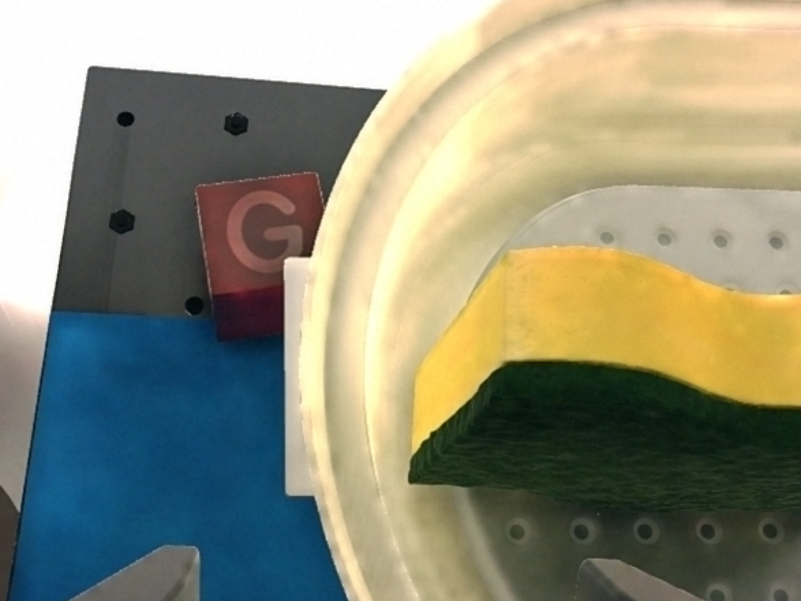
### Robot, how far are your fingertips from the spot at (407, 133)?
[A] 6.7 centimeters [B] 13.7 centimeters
[B]

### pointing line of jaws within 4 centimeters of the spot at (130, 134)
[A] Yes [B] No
[B]

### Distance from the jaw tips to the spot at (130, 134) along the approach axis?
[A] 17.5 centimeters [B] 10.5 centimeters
[A]

